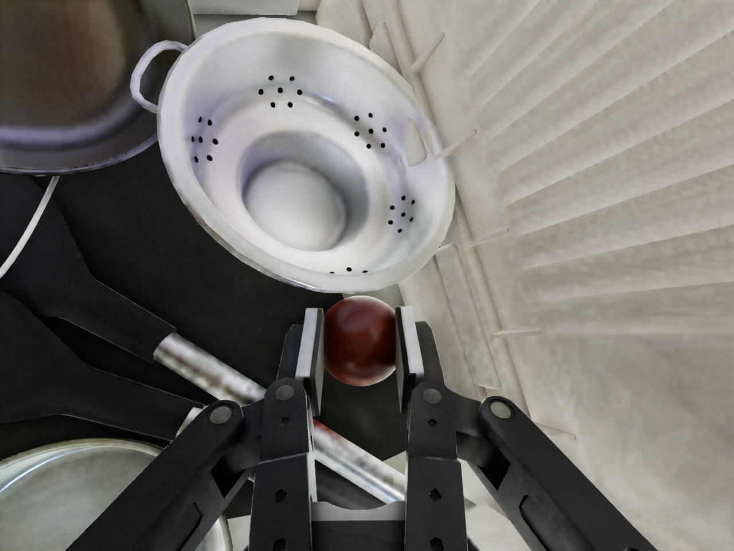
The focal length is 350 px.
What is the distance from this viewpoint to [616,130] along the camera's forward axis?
0.086 metres

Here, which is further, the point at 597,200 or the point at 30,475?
the point at 30,475

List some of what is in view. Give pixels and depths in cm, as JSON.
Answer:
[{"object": "small colander", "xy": [243, 121], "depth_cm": 13.9}, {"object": "dark red ball", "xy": [369, 334], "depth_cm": 13.3}]

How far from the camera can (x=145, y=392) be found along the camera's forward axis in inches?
4.73

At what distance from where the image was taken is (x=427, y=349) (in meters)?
0.125

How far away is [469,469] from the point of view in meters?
0.170

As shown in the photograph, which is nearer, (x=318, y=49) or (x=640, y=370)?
(x=640, y=370)

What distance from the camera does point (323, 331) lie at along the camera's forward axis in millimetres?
139

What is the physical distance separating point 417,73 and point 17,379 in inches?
7.02

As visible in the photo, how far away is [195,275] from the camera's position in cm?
15.3

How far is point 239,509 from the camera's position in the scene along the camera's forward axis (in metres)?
0.146

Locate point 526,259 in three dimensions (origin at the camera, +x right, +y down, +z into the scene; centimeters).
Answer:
(5.4, -0.6, 12.1)

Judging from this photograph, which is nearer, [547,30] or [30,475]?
[547,30]

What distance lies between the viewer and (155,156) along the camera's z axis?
0.154 meters

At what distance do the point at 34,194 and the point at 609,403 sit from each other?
0.649 ft

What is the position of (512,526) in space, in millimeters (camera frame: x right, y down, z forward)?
(59, 101, 142)

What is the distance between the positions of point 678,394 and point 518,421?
0.125ft

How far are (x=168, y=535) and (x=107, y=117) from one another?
4.91 inches
